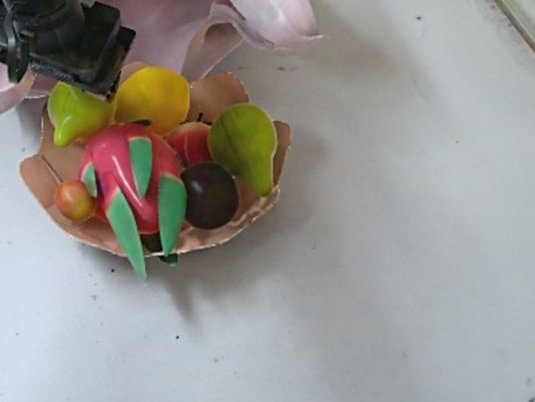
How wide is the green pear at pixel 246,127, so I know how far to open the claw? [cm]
6.1 centimeters
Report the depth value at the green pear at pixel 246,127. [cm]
98.3 centimeters
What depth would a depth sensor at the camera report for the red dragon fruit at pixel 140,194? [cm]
95.2 centimeters
